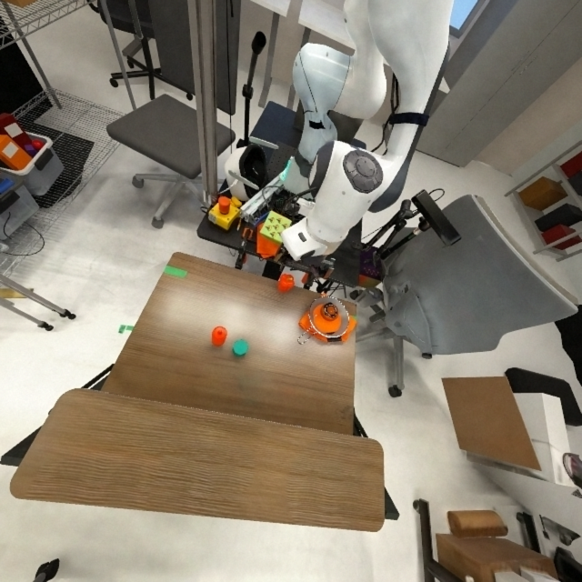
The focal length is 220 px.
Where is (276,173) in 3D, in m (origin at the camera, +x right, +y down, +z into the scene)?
(-0.060, -0.502, 0.946)

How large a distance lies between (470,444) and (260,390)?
1.553 m

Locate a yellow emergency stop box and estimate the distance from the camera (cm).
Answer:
[223,219], 71.5 cm

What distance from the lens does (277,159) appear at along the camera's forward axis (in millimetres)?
987

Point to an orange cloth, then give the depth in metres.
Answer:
[332,328], 0.702 metres

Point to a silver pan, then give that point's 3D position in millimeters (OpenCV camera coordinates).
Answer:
[342,310], at (169, 64, 728)

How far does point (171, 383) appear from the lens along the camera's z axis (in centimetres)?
53.8

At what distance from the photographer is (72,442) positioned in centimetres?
35.9

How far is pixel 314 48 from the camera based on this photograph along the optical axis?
20.83 inches

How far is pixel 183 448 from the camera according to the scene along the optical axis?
394 millimetres

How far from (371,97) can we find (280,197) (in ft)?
1.382

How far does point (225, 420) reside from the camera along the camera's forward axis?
428 millimetres

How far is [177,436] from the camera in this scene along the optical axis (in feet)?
1.308

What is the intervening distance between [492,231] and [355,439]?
608 millimetres

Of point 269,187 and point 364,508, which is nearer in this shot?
point 364,508

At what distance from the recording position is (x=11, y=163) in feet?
3.496

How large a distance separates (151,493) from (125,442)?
0.092 metres

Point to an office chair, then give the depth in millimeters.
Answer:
(169, 130), 1187 millimeters

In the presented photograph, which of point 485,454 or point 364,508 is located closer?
point 364,508

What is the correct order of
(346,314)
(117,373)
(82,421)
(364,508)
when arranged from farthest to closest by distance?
1. (346,314)
2. (117,373)
3. (364,508)
4. (82,421)

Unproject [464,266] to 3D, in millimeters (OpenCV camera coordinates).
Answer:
(552, -77, 707)
